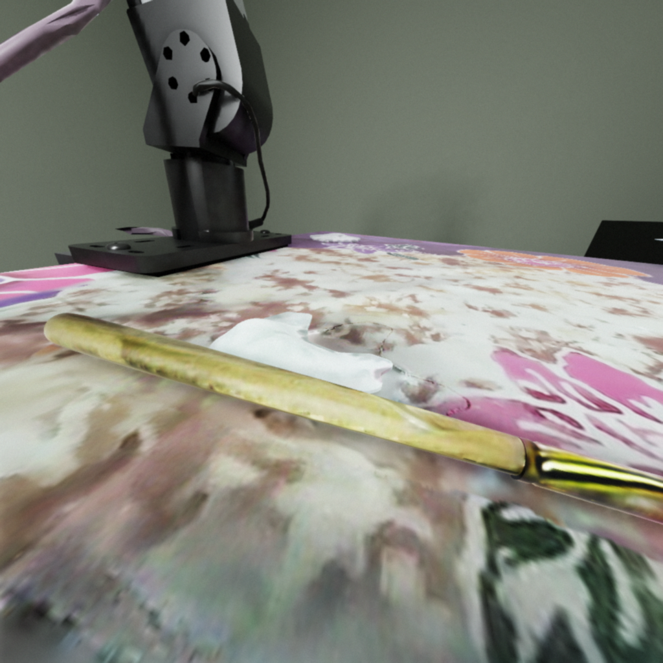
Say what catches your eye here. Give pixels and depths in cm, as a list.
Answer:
- wooden handled paintbrush [370,408]: 5.1 cm

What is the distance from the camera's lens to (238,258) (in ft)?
0.74

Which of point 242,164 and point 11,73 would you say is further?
point 242,164

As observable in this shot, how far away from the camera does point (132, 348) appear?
0.06 metres

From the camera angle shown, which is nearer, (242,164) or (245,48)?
(245,48)

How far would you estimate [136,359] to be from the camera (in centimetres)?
6.3

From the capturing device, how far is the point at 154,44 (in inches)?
6.03

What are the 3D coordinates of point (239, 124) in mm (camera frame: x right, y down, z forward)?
(-66, -149, 176)

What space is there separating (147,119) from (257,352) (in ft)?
0.67

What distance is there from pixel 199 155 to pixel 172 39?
0.06m

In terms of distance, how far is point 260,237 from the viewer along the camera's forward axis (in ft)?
0.85

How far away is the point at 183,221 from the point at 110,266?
0.07m

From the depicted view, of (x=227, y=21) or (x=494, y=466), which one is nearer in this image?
(x=494, y=466)

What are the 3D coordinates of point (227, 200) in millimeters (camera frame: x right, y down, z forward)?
(-86, -109, 203)

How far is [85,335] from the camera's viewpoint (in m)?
0.07

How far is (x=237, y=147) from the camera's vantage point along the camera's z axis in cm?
20.9

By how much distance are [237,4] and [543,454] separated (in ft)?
0.98

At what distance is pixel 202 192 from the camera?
0.630ft
